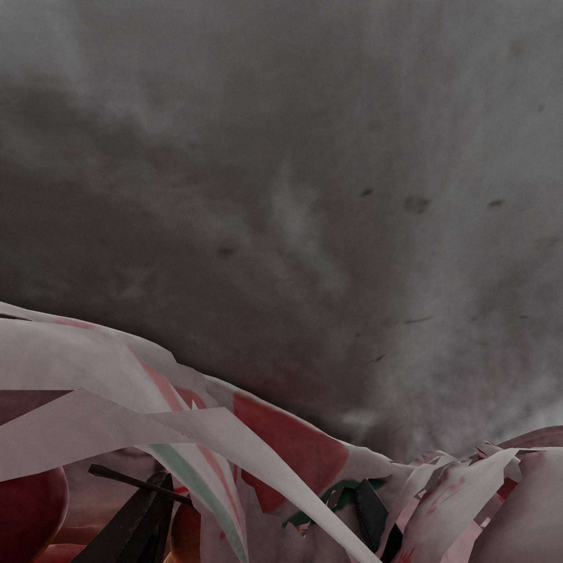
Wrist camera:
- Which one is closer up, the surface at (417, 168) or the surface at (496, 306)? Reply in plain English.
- Looking at the surface at (417, 168) and the surface at (496, 306), what sits nearer the lens is the surface at (417, 168).
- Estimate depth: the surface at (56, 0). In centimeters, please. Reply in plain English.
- The depth at the surface at (56, 0) is 5 cm.
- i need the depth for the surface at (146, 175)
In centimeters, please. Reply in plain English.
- The z-distance from the camera to the surface at (146, 175) is 6 cm.
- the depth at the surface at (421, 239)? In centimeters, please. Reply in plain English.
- The range from the camera to the surface at (421, 239) is 9 cm.
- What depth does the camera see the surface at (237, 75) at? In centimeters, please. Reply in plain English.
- The camera is separated from the surface at (237, 75) by 6 cm.
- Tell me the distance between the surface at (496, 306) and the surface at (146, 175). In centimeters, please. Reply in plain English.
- The vector from the surface at (496, 306) to the surface at (146, 175) has a length of 11 cm.
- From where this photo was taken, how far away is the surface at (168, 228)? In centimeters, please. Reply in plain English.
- In this image, the depth of the surface at (168, 228) is roughly 7 cm.
